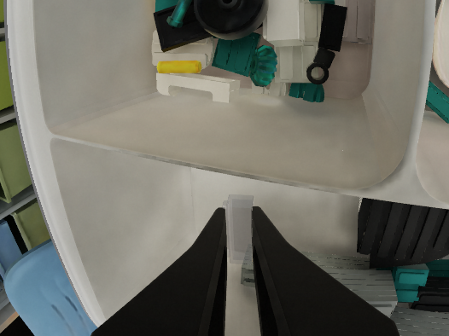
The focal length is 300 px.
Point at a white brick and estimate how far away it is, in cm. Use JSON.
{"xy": [283, 29], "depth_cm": 8.8}
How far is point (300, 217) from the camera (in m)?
0.14
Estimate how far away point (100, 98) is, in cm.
9.2
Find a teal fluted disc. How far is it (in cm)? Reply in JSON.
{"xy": [259, 67], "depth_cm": 10.1}
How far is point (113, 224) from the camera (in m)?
0.11
